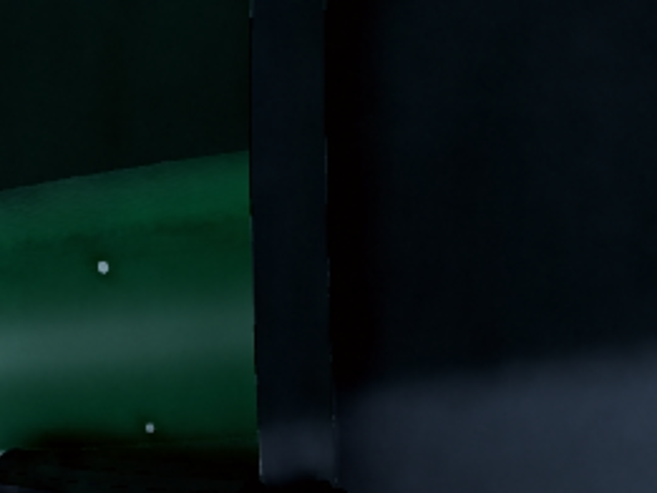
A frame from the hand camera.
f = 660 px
**Is point (537, 474) more than 6 centimeters from where the picture was taken?
1) Yes
2) No**
1)

**Where along the depth axis is point (602, 16), counting from the camera?
1) 5.3 centimeters
2) 19.1 centimeters
3) 10.1 centimeters
4) 36.4 centimeters**
3)

**What's the depth to point (454, 237)?
1) 5.9 centimeters
2) 10.4 centimeters**
2)

**Estimate the camera's range to point (426, 222).
1) 14.9 centimeters
2) 30.4 centimeters
3) 10.4 centimeters
4) 21.3 centimeters**
3)

**Please tell me the depth of point (33, 169) as seen from the camera.
1) 48.5 centimeters
2) 17.0 centimeters
3) 34.2 centimeters
4) 24.1 centimeters**
4)

**Point (341, 333): less than 6.5 centimeters from camera?
1) No
2) Yes**
1)

**In three-dimensional space, how far apart are point (454, 237) and point (537, 474)?
1) 2.5 centimeters
2) 4.3 centimeters**
2)

